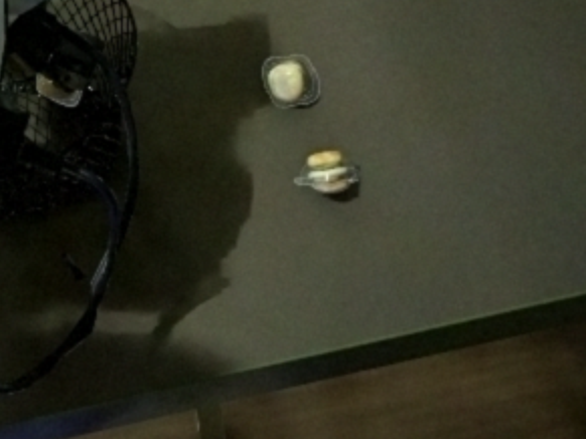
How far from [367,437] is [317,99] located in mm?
927

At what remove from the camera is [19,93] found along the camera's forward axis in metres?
1.488

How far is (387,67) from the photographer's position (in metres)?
1.490

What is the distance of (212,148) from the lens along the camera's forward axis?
4.790 ft

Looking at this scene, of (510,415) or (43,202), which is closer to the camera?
(43,202)

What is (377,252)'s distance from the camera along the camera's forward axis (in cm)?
141.4

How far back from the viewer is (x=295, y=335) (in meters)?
1.384

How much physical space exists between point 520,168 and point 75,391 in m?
0.345

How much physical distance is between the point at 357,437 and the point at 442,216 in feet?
3.110

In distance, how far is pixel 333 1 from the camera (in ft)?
4.990

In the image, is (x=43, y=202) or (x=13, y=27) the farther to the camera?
(x=43, y=202)

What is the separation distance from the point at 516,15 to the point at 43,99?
346 millimetres

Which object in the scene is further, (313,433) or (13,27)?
(313,433)

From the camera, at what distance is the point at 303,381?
1.406 meters

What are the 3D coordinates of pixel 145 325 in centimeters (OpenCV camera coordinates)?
(-9.9, 7.1, 139.1)

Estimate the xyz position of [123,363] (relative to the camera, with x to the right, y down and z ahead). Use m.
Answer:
(-0.112, 0.096, 1.377)

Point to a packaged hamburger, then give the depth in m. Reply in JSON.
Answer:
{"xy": [327, 170], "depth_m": 1.409}

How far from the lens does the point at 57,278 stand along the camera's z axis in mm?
1411
